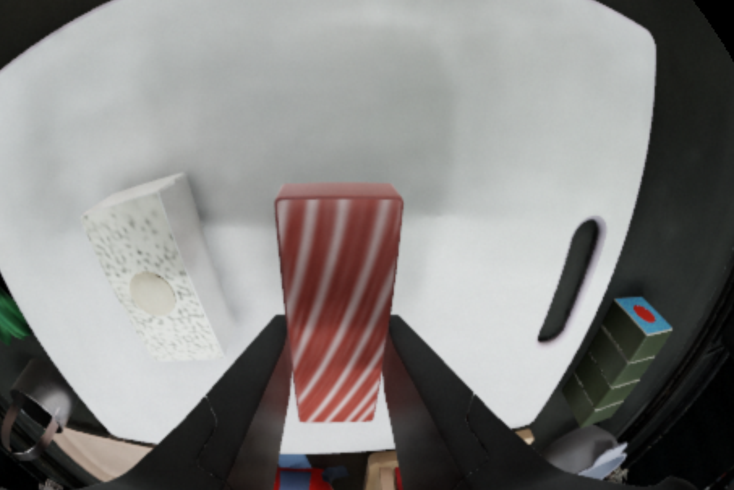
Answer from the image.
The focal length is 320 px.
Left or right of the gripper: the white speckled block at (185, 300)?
left
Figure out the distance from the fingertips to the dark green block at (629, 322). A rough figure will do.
0.18 meters
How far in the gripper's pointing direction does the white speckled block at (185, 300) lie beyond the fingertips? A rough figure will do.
0.02 meters
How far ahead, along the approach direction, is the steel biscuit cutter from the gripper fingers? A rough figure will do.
0.03 meters
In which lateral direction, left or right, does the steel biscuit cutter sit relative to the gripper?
left
